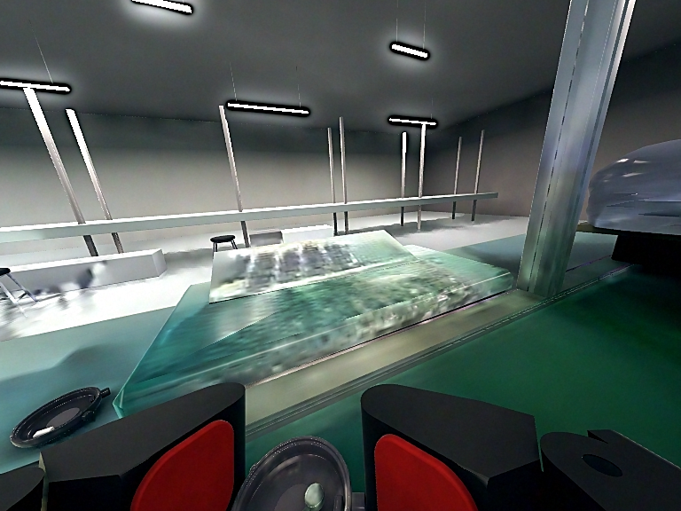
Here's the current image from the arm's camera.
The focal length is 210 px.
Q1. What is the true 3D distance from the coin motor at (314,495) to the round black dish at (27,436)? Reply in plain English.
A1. I'd say 9.7 inches.

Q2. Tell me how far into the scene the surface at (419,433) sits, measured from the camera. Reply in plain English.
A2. It's roughly 2.5 inches from the lens.

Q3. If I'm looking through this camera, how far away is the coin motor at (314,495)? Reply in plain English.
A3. About 3.2 inches.

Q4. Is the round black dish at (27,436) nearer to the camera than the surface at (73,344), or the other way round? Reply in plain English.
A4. The round black dish at (27,436) sits closer.

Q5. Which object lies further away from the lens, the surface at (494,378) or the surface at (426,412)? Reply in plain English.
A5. It would be the surface at (494,378).

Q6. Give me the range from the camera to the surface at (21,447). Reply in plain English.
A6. It's roughly 6.0 inches from the lens.

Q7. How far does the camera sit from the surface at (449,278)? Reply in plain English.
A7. The camera is 12.4 inches from the surface at (449,278).

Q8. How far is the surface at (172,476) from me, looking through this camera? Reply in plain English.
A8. The surface at (172,476) sits about 2.4 inches away.

